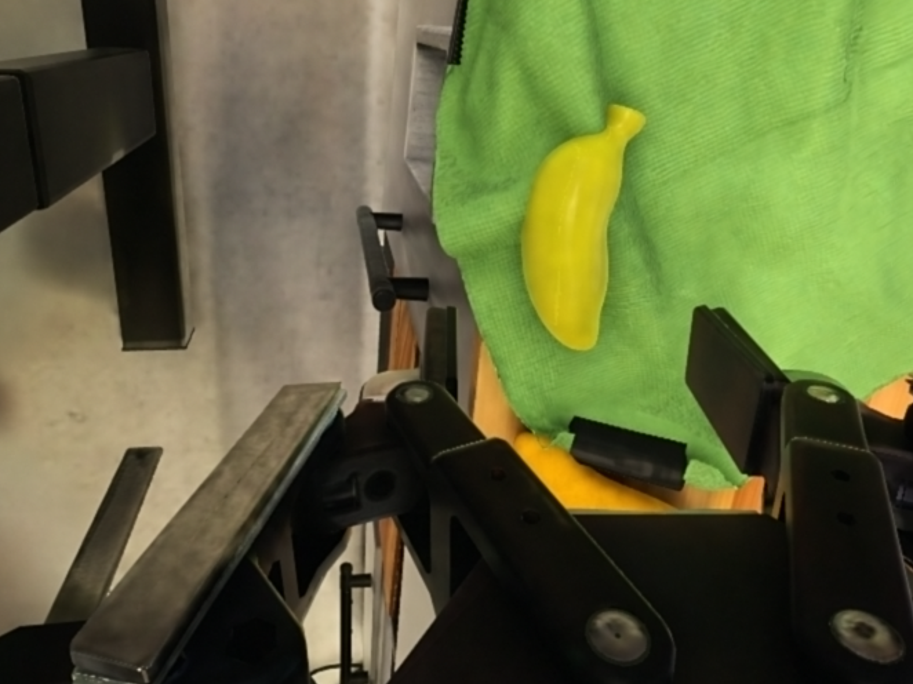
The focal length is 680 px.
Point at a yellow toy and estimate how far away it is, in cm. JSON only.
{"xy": [578, 250], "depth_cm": 23.8}
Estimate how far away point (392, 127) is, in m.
0.726
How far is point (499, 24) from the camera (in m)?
0.251
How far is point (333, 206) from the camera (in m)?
0.845
